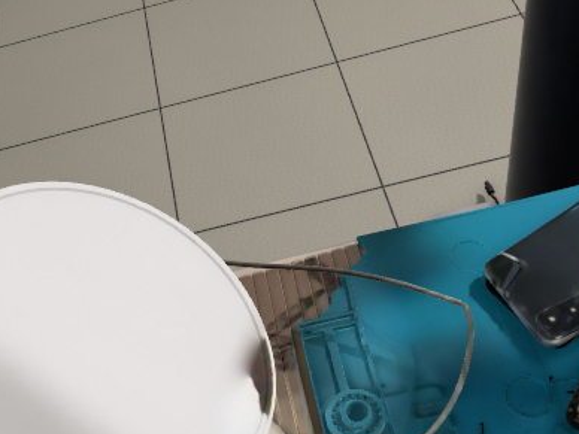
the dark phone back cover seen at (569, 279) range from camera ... 61.2 cm
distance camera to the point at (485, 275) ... 62.5 cm
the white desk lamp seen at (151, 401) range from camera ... 38.2 cm
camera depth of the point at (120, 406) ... 37.2 cm
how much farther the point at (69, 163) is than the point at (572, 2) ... 97.7 cm
